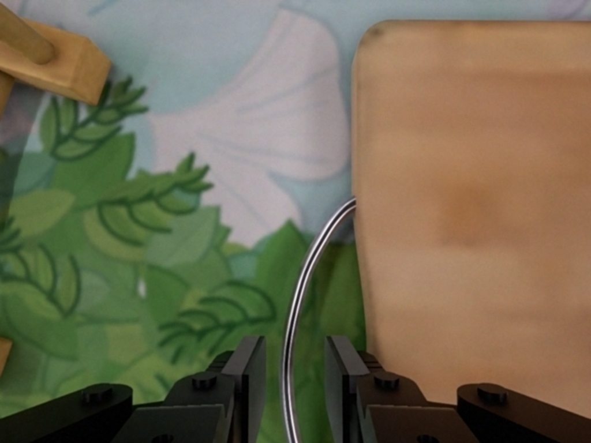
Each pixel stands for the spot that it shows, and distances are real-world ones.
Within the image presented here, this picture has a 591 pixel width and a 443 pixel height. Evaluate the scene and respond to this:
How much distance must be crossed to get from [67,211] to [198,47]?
0.08 m

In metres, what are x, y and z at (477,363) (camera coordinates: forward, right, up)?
(0.113, 0.059, -0.046)

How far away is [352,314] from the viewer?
0.432ft

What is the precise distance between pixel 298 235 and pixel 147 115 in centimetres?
7.5

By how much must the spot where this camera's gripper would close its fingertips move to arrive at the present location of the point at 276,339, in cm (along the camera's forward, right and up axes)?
(2.4, -0.7, 0.3)

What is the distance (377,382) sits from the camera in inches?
2.74

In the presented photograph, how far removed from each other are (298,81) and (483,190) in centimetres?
7.9

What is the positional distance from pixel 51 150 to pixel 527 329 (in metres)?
0.18

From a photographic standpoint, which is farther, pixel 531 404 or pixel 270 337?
pixel 270 337

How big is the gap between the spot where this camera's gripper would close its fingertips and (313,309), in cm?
2.9

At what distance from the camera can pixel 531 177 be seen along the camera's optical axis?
4.61 inches

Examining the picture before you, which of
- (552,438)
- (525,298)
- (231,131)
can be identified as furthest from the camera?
(231,131)

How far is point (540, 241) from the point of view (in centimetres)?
11.6

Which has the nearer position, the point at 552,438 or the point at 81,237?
the point at 552,438

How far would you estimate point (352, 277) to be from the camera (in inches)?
5.21

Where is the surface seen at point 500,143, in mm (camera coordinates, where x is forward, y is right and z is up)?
(118, 69, 26)

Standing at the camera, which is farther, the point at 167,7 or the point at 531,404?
the point at 167,7

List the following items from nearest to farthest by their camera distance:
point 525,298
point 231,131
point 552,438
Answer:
1. point 552,438
2. point 525,298
3. point 231,131

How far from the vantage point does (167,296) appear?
131 mm

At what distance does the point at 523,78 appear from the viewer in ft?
0.39

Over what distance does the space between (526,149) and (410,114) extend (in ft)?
0.13

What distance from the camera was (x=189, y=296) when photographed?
5.18 inches

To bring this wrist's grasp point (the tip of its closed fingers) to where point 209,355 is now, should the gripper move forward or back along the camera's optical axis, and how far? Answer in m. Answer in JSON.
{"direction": "forward", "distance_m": 0.023}

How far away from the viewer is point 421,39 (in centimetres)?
12.0

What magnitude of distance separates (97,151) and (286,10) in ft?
0.30

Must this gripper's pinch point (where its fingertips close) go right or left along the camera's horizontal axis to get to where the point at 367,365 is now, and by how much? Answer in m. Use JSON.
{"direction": "right", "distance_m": 0.020}

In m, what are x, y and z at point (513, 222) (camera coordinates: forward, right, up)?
(0.116, 0.073, 0.000)
